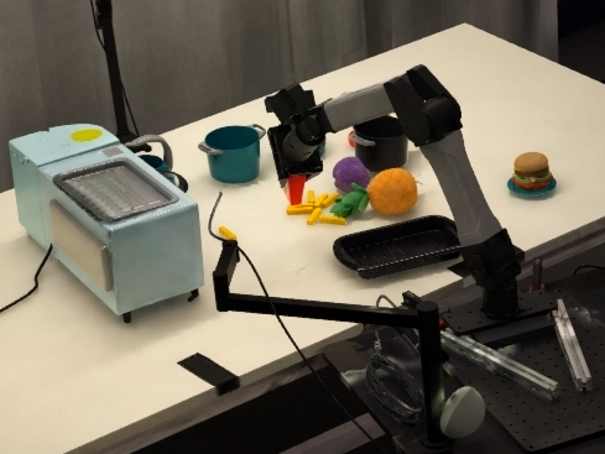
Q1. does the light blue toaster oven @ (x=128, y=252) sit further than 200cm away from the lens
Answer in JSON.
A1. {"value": true}

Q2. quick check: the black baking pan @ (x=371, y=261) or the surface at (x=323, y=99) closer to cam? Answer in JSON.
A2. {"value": "black baking pan @ (x=371, y=261)"}

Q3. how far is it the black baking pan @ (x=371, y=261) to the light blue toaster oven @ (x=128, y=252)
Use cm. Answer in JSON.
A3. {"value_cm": 49}

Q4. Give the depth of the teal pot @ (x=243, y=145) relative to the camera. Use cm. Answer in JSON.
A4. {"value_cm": 465}

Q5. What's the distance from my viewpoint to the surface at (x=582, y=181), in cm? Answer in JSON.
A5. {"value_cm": 450}

